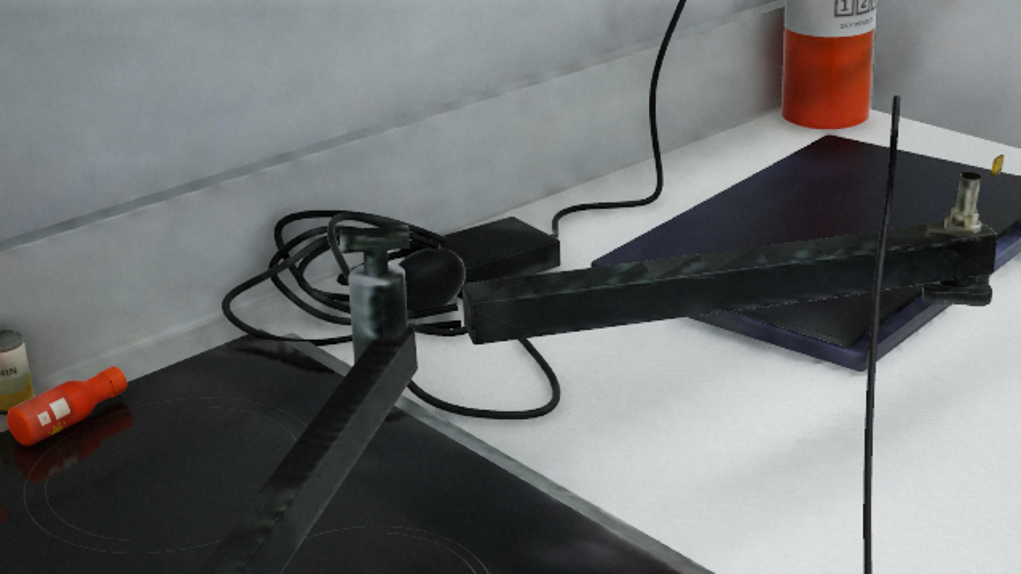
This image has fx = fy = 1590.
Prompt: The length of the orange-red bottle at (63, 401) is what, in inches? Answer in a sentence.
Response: Judging from the image, the orange-red bottle at (63, 401) is about 3 inches long.

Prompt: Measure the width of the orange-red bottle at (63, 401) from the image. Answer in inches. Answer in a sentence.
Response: Width-wise, the orange-red bottle at (63, 401) comes in at 1 inch.

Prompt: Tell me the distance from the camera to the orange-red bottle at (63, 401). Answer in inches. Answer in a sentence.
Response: The photo places the orange-red bottle at (63, 401) at a depth of 40 inches.

